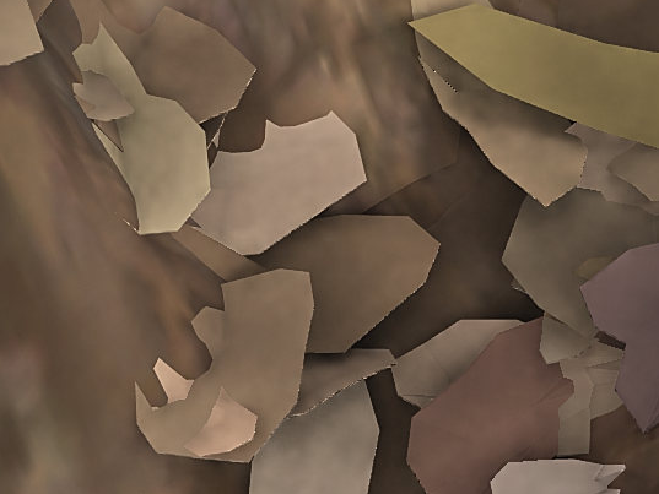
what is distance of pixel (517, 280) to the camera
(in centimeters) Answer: 46.1 cm
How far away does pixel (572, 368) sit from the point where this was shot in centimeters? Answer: 45.7 cm
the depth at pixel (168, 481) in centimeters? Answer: 44.6 cm
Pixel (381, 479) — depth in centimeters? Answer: 45.9 cm
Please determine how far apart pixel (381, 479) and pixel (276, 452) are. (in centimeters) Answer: 1.6 cm
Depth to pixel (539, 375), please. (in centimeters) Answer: 45.7 cm
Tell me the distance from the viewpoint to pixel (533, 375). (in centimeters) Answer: 45.8 cm
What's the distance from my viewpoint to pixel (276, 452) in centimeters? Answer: 45.2 cm
